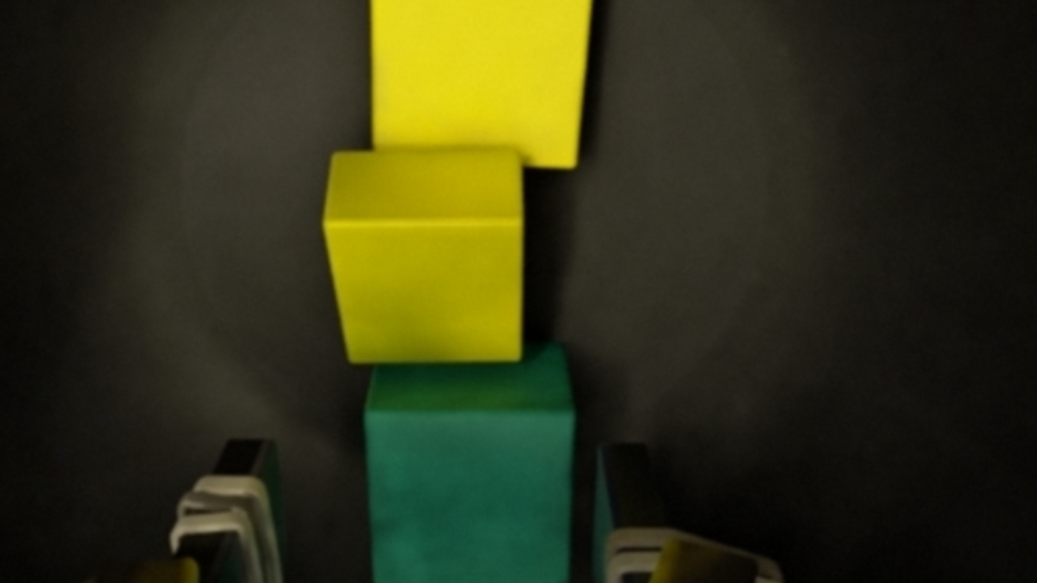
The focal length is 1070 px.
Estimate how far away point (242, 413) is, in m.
0.18
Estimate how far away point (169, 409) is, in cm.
17.8
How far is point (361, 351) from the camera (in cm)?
16.1
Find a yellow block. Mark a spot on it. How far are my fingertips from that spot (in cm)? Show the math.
Where the fingertips would meet: pixel (438, 491), depth ≈ 16.1 cm
Yellow block: pixel (458, 22), depth ≈ 14.2 cm
Ahead = object depth − fingertip depth = 14.2 − 16.1 = -1.9 cm
Right of the fingertips ≈ 0.4 cm
Down from the fingertips ≈ -6.4 cm
Straight-line distance = √(ahead² + right² + down²) = √((-1.9)² + 0.4² + (-6.4)²) = 6.7 cm
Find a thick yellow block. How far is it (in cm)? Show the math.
Pixel: (427, 293)
Opposite edges: (423, 150), (423, 362)
Size in the image = 362 − 150 = 212 px
Real size ≈ 3.2 cm
Depth = focal length × real size ÷ size in the image = 1070 × 3.2 ÷ 212 = 16.2 cm
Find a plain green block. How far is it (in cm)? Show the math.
Pixel: (485, 515)
Opposite edges: (367, 463), (573, 463)
Size in the image = 573 − 367 = 206 px
Real size ≈ 3.0 cm
Depth = focal length × real size ÷ size in the image = 1070 × 3.0 ÷ 206 = 15.6 cm
